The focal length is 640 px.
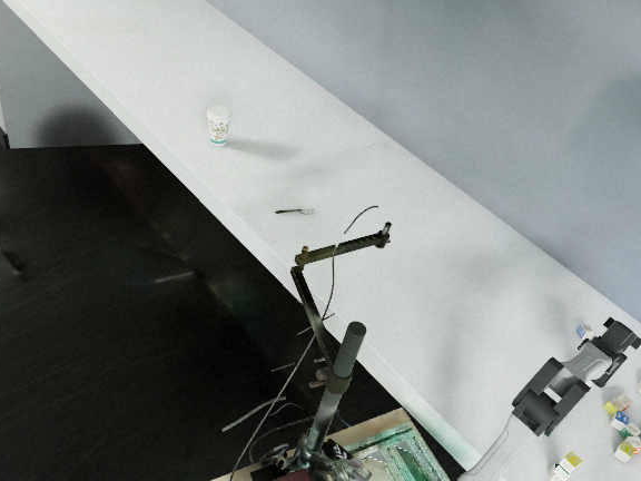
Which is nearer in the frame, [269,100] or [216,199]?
[216,199]

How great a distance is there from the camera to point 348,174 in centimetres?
222.0

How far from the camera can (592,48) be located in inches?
68.16

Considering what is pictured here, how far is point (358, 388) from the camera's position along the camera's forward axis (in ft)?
9.385

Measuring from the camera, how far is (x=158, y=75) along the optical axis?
2481 millimetres

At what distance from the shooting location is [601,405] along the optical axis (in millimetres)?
1669

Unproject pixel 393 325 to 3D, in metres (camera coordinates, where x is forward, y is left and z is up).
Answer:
(1.750, -0.199, -0.232)

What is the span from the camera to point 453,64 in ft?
6.866

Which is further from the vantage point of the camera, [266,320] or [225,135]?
[266,320]

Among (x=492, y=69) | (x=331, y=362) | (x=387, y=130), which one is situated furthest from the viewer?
(x=387, y=130)

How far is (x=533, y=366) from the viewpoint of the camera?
1.726 metres

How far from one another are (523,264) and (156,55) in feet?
5.390

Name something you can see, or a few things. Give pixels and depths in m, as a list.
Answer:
- paper cup (217, 130): 2.159 m

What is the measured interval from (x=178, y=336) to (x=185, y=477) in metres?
0.668

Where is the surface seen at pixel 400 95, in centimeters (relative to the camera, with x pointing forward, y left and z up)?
(231.8, -28.8, 52.6)

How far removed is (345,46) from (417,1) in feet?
1.314

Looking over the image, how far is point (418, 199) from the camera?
218.0cm

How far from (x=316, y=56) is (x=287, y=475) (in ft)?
5.733
